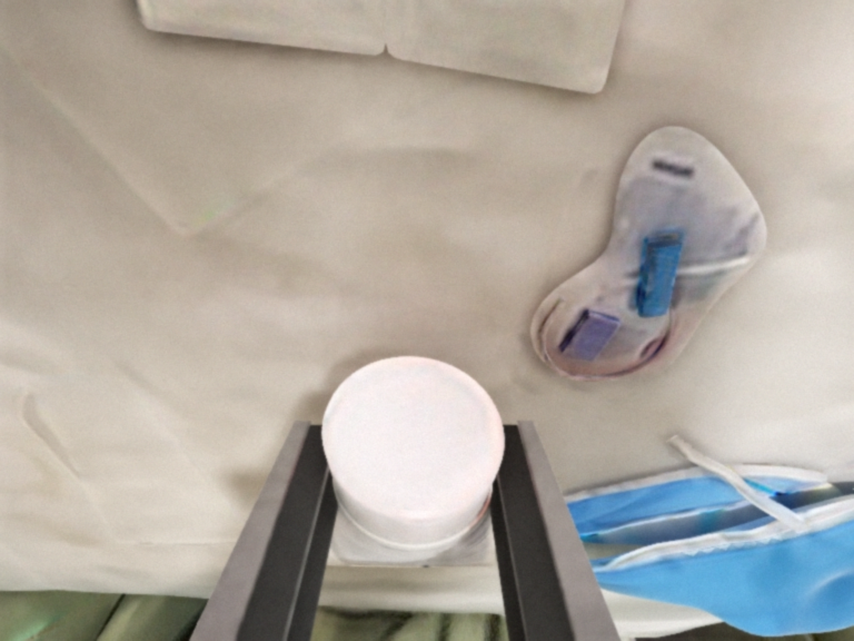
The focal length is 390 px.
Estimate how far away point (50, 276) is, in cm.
13.8
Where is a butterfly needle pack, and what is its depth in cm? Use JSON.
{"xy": [609, 333], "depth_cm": 14.7}
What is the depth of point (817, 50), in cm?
10.1
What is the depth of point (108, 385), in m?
0.169
